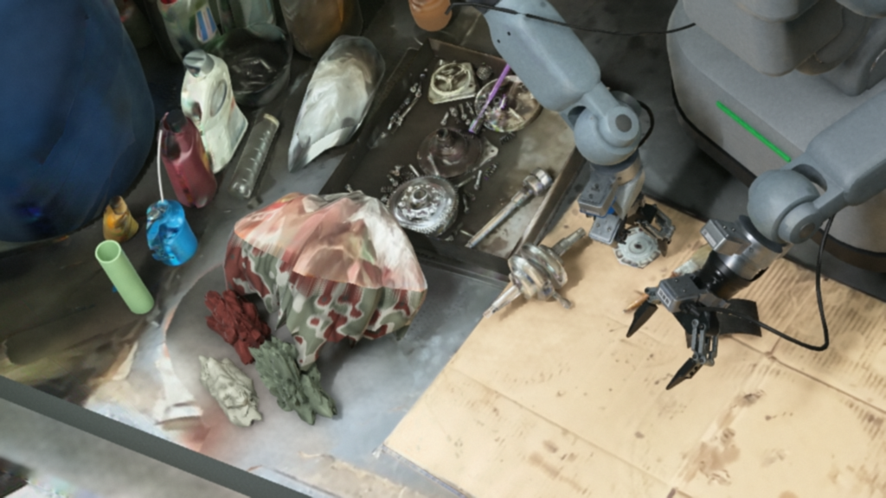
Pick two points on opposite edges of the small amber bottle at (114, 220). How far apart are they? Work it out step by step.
Actual size ≈ 7.0 cm
Edge pixels: (106, 206), (127, 240)
Apparent size = sqrt((127 - 106)^2 + (240 - 206)^2) = 40 px
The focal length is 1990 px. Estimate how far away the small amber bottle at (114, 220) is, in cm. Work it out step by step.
Distance from the camera = focal length * actual size / apparent size = 1990 * 7.0 / 40 = 348.2 cm
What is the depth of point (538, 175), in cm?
321.9
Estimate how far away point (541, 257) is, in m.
3.068
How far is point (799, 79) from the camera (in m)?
2.934
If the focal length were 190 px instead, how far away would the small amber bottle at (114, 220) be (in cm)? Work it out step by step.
Distance from the camera = focal length * actual size / apparent size = 190 * 7.0 / 40 = 33.2 cm
